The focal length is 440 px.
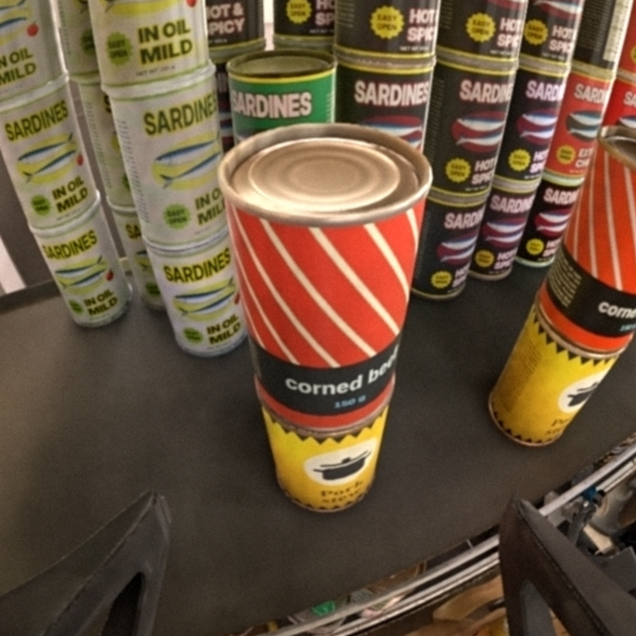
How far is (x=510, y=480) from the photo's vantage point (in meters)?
0.220

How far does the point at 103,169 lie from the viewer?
236mm

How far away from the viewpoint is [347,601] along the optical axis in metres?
0.284

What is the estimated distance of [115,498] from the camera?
21.6 cm

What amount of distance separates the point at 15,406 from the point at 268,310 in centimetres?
25.2

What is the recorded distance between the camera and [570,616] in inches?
2.20

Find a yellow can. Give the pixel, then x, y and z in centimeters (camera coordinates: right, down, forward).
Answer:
(322, 480), at (0.1, 7.1, 18.3)

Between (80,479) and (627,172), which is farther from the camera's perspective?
(80,479)

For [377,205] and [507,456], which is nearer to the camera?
[377,205]

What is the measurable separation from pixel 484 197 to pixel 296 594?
25.4 cm

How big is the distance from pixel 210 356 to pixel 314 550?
142 mm

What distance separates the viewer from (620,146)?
0.135 meters

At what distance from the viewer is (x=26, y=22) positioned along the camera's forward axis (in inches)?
6.17

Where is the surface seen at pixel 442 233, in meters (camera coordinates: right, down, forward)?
(0.081, -0.056, 0.278)

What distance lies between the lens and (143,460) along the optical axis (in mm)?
234

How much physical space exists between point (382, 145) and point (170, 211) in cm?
12.7

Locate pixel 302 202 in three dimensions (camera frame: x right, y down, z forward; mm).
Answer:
(-4, -26, 98)

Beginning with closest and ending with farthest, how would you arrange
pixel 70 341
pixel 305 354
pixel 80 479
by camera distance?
pixel 305 354
pixel 80 479
pixel 70 341
